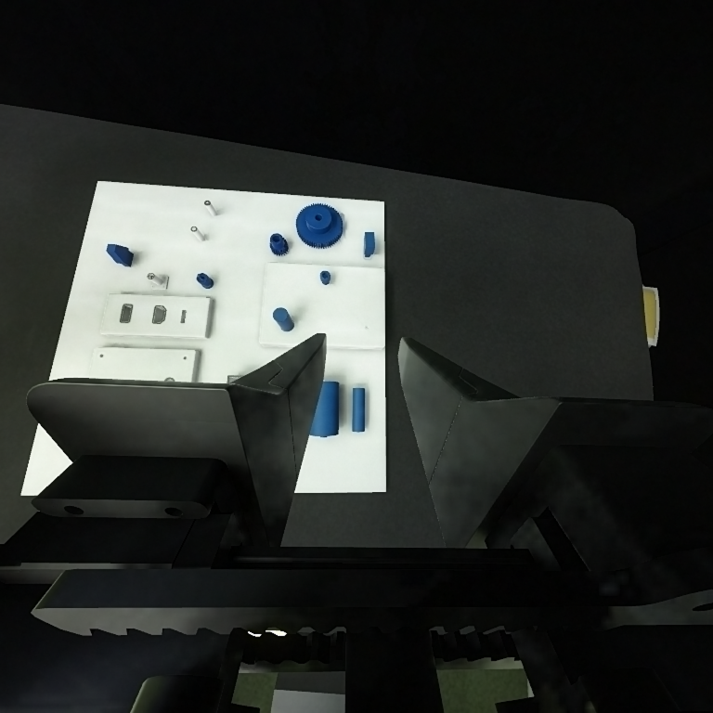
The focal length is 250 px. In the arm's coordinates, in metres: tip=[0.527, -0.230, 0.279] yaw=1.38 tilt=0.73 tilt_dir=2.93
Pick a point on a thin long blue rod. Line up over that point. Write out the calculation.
Thin long blue rod: pixel (360, 392)
Spot straight below the gripper: (347, 381)
Offset right in the picture: about 0.016 m
Offset up in the picture: about -0.013 m
Picture right, in the arm's axes = (cos(yaw), sin(yaw)) = (cos(1.38), sin(1.38)) = (0.190, 0.982)
Picture up, in the arm's axes = (-sin(yaw), cos(yaw)) = (-0.982, 0.190)
Move = offset right * picture right + offset up * picture up = 0.016 * (0.190, 0.982) + (-0.013) * (-0.982, 0.190) = (0.016, 0.013) m
New position = tip + move = (0.527, -0.230) + (0.016, 0.013) = (0.543, -0.217) m
Length of the move = sqrt(0.016^2 + 0.013^2) = 0.021 m
Lined up to begin with (within 0.02 m)? 0.021 >= 0.02, so no
